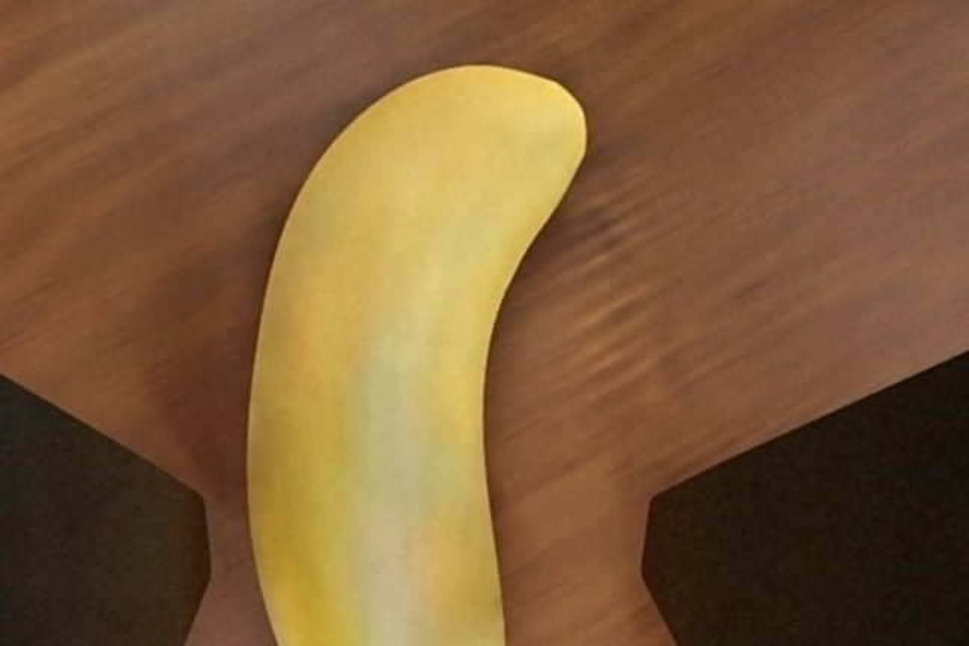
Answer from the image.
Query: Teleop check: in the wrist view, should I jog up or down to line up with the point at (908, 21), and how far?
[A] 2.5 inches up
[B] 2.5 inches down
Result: A
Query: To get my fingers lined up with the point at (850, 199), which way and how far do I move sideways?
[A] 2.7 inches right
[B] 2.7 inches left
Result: A
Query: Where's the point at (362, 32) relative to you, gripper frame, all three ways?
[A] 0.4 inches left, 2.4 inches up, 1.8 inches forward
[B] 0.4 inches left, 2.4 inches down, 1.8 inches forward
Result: A
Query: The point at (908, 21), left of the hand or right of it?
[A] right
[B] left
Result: A
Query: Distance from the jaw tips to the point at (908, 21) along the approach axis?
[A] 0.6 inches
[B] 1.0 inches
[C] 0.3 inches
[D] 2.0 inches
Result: D
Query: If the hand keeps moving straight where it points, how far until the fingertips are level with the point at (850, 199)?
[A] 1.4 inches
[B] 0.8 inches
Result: A
